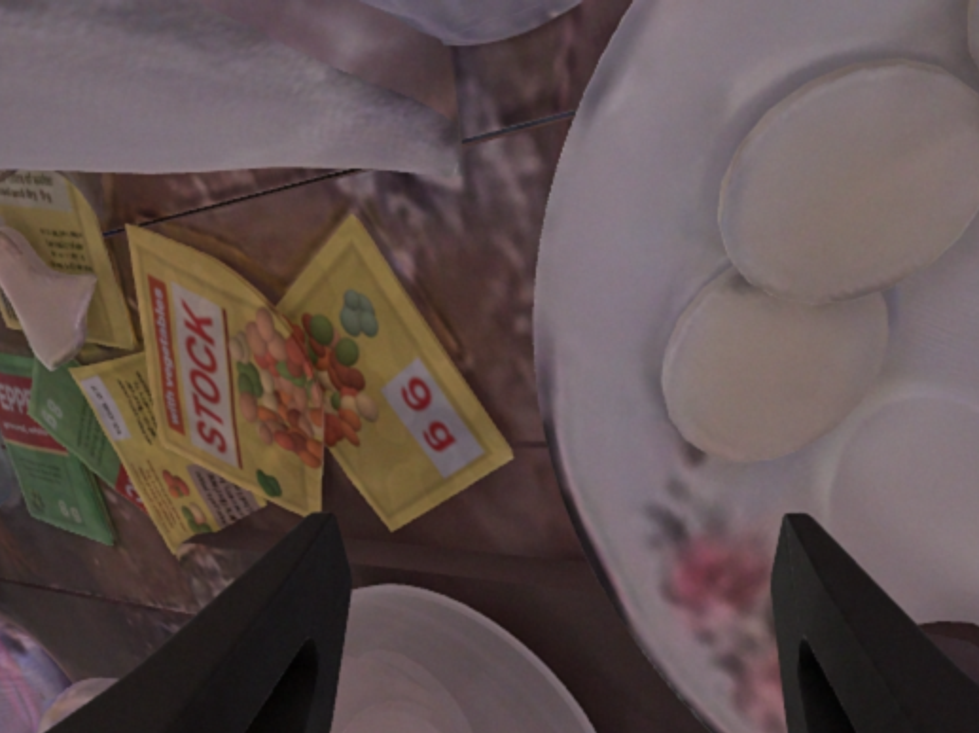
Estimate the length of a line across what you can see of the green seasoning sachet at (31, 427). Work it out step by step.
Actual span: about 9.1 cm
Edge pixels: (0, 352), (74, 531)
Span in the image = sqrt((74 - 0)^2 + (531 - 352)^2) = 194 px
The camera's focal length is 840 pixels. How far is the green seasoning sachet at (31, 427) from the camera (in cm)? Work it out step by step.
Distance from the camera = focal length * actual span / span in the image = 840 * 9.1 / 194 = 39.4 cm
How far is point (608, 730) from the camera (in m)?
0.248
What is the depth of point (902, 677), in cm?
7.2
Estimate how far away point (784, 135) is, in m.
0.135
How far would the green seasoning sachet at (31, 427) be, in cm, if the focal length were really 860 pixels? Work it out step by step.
Distance from the camera = focal length * actual span / span in the image = 860 * 9.1 / 194 = 40.3 cm
